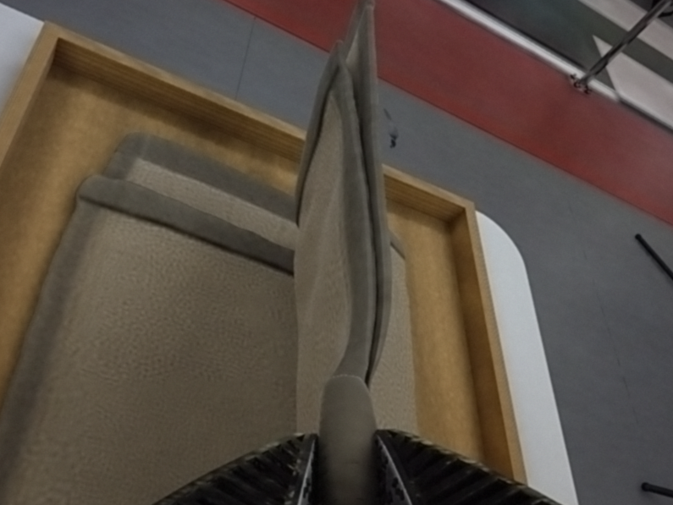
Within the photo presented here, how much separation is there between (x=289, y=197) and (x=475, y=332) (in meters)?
0.12

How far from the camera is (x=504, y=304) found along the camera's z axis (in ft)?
1.34

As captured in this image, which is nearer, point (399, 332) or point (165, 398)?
point (165, 398)

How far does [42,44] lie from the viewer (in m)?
0.30

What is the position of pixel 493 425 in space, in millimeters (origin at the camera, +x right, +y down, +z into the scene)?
(77, 85, 318)

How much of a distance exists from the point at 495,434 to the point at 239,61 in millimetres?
1654

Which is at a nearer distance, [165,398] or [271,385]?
[165,398]

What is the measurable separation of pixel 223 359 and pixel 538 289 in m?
1.74

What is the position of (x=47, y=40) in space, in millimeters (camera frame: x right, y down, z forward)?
(-136, -100, 304)

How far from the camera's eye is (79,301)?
24.5 cm

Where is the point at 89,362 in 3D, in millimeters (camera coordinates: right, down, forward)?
(-91, 40, 234)

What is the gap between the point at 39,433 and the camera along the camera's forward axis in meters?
0.21

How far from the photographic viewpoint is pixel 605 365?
183.3 cm

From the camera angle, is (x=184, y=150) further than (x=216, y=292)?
Yes

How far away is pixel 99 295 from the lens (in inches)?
9.88

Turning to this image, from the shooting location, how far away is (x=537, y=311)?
71.74 inches

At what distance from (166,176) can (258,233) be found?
52 mm

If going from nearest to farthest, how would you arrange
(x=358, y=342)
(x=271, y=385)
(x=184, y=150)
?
(x=358, y=342), (x=271, y=385), (x=184, y=150)

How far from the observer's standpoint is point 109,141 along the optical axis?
12.20 inches

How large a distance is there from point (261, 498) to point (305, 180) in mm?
179

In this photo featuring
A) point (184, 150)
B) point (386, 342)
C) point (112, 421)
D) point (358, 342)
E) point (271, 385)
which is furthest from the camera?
point (184, 150)

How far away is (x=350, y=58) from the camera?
24.3 cm
